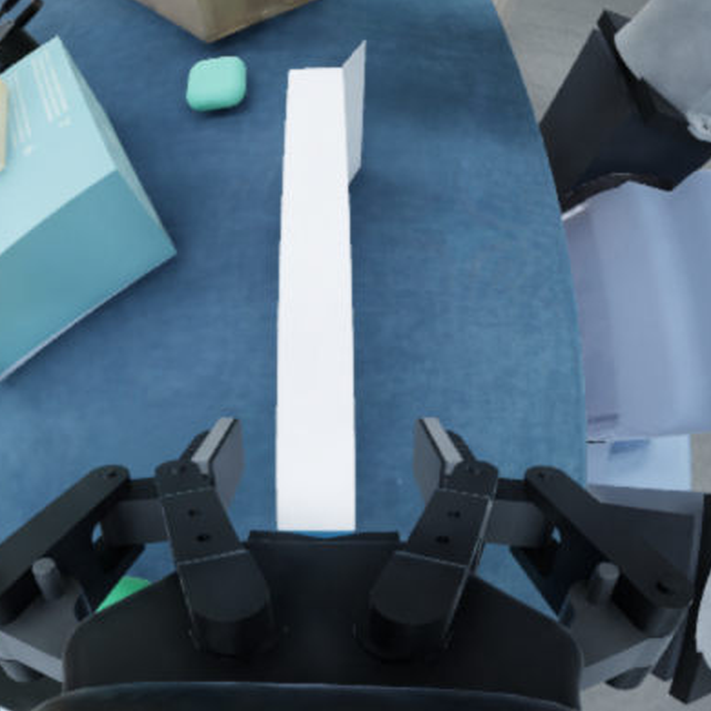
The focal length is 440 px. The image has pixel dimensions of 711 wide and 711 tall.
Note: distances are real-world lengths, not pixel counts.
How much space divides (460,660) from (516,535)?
0.058 meters

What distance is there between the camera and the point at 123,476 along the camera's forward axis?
98 millimetres

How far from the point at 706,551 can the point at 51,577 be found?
0.379 meters

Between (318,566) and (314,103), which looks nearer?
(318,566)

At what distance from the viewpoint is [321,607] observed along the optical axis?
0.063 m

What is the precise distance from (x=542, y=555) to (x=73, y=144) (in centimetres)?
25.5

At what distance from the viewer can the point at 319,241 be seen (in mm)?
147

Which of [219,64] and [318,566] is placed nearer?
[318,566]

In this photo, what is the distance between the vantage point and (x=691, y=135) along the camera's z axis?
309 mm

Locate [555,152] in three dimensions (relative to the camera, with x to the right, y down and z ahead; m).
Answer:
(0.269, -0.265, 0.494)

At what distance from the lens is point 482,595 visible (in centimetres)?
6.5

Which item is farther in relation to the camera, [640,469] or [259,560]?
[640,469]

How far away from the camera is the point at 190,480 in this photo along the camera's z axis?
0.100 meters

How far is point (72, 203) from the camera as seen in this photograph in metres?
0.163

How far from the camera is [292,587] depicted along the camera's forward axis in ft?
0.221

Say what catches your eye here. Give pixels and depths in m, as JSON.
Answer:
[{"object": "black kettle", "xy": [20, 41], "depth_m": 0.255}, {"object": "white usb hub box", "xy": [329, 401], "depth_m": 0.136}]

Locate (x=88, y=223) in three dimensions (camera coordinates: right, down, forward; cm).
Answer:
(-13.2, -6.6, 18.2)

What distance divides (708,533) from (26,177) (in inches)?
19.34
